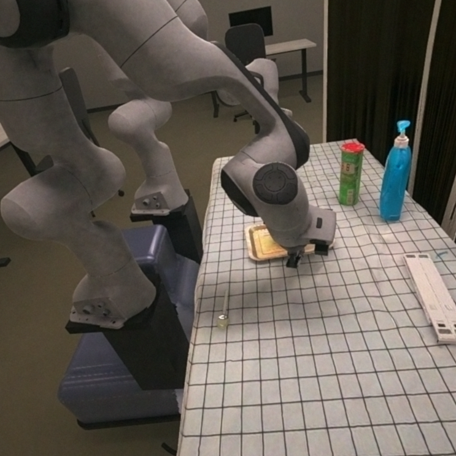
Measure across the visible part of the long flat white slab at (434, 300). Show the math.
Actual size: about 7.1 cm
Endpoints: (422, 306), (449, 293)
Apparent size = sqrt((449 - 422)^2 + (306 - 293)^2) = 30 px
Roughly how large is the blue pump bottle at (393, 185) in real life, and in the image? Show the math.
Actual size: about 21.9 cm
Endpoints: (387, 220), (401, 147)
Apparent size = sqrt((401 - 387)^2 + (220 - 147)^2) = 74 px
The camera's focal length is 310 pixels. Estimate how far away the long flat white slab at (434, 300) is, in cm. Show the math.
Distance from the camera = focal length * actual size / apparent size = 310 * 7.1 / 30 = 73.4 cm
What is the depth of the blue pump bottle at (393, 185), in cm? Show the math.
Distance from the camera = focal length * actual size / apparent size = 310 * 21.9 / 74 = 91.7 cm
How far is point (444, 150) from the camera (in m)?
1.200
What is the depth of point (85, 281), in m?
0.762
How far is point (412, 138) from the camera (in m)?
1.543
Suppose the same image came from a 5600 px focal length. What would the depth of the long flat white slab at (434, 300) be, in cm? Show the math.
Distance from the camera = focal length * actual size / apparent size = 5600 * 7.1 / 30 = 1325.3 cm
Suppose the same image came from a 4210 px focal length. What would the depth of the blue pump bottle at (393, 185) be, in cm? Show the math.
Distance from the camera = focal length * actual size / apparent size = 4210 * 21.9 / 74 = 1245.9 cm
